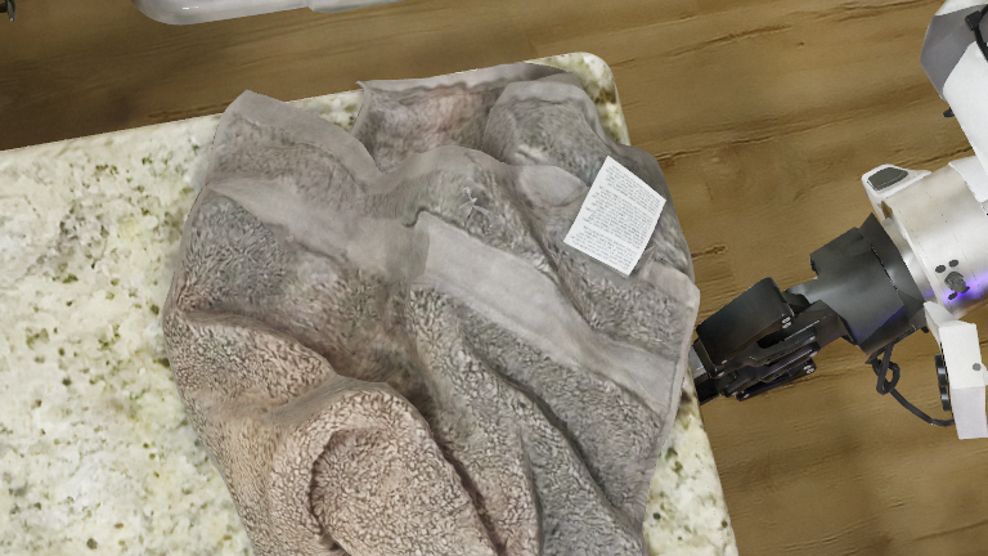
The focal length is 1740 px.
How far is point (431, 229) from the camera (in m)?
0.98
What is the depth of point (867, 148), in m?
2.01
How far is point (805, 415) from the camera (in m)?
1.89
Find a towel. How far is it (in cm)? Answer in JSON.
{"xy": [534, 379], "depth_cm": 96.4}
